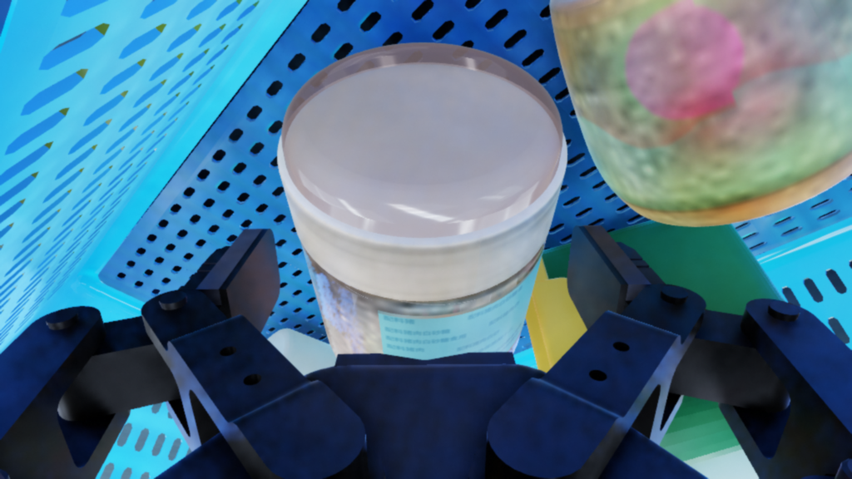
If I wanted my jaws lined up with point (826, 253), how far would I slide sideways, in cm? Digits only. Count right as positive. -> 14.8
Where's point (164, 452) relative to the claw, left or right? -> left
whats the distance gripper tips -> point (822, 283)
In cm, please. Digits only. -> 15.0
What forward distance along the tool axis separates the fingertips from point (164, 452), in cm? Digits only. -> 3.5
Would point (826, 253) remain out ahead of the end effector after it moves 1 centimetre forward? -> Yes.
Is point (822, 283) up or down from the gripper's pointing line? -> down
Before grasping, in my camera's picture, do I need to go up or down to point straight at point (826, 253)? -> down
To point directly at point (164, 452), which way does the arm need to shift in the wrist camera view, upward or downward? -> down
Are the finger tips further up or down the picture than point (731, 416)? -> Up.
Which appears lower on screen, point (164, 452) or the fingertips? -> Point (164, 452).
